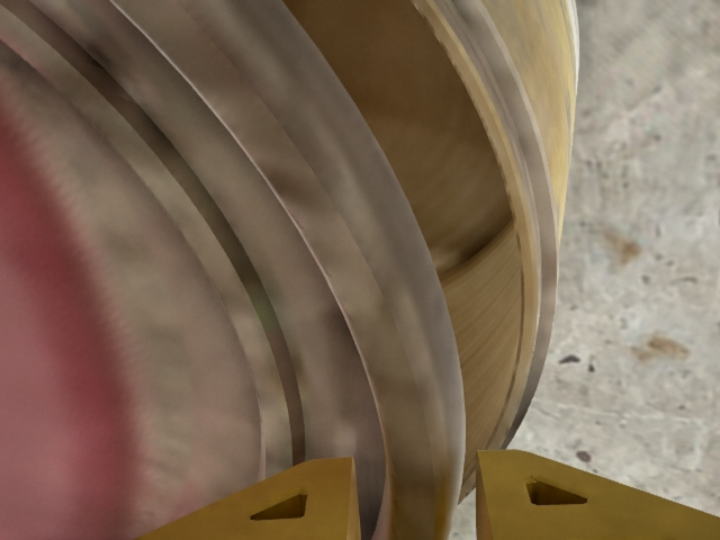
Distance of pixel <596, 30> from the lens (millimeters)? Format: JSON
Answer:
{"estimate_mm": 215}
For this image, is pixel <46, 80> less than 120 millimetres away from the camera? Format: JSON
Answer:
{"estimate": true}
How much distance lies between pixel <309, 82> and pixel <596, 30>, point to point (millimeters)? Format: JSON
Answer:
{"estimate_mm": 155}
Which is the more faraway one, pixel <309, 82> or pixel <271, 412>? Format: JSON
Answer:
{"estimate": "pixel <271, 412>"}
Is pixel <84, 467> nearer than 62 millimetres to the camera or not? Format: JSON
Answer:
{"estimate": false}
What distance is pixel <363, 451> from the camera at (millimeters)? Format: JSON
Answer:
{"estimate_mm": 104}
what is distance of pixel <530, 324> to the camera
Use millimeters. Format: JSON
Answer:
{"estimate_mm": 137}
